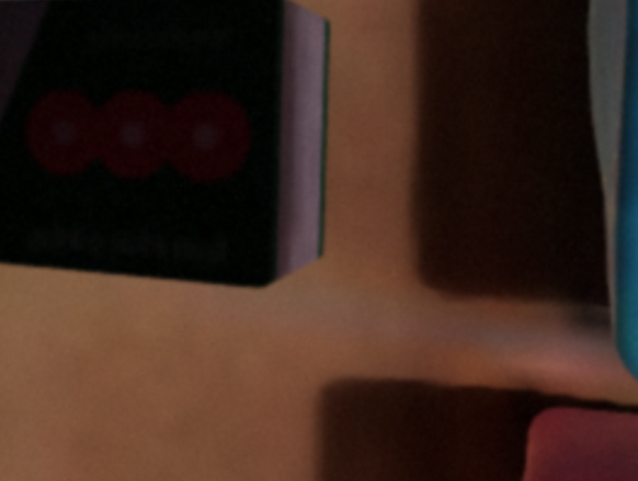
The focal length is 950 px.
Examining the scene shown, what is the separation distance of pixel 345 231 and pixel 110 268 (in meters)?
0.07

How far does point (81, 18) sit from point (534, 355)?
10.9cm

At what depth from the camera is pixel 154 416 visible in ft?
0.70

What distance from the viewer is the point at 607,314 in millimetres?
191

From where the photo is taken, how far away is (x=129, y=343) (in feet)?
0.70

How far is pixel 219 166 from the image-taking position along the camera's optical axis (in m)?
0.14

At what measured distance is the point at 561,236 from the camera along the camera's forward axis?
0.19m

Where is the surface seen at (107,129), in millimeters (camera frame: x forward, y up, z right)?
(140, 17, -32)

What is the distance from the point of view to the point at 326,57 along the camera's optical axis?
0.17 m

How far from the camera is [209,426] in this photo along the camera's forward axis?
0.692 ft

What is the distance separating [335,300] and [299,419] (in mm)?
26

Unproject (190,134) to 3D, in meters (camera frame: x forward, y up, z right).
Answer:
(0.138, 0.015, -0.019)

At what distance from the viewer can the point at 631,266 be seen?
125mm

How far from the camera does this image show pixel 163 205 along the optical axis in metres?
0.14

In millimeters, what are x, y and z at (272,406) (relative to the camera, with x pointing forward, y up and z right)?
(207, -35, -11)
